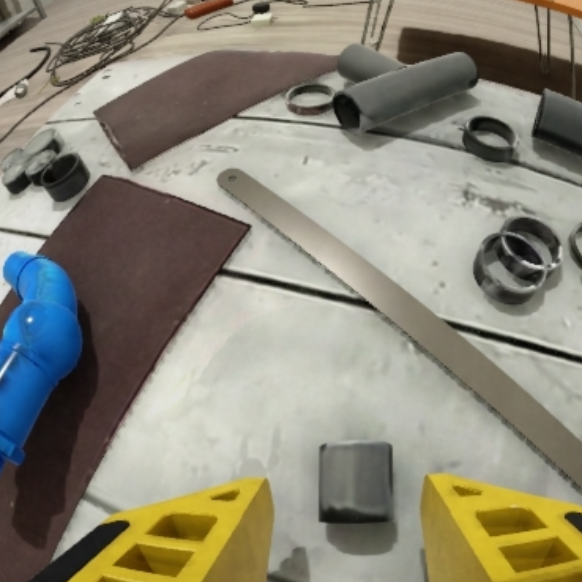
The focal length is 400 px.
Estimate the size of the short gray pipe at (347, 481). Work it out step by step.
True span ~ 2.1 cm
Edges: (318, 481), (394, 481)
Span in the image = 394 - 318 = 76 px
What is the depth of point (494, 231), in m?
0.16
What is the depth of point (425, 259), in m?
0.15
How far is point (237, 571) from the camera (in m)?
0.06
